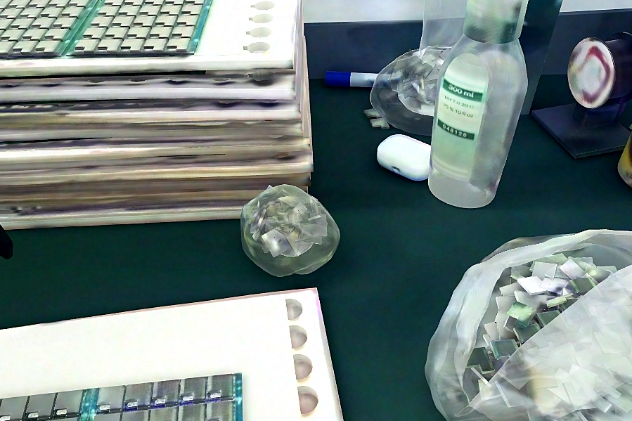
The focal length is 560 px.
What's the clear bottle near <481, 92>'s width (inches)? Just the number. -> 2.9
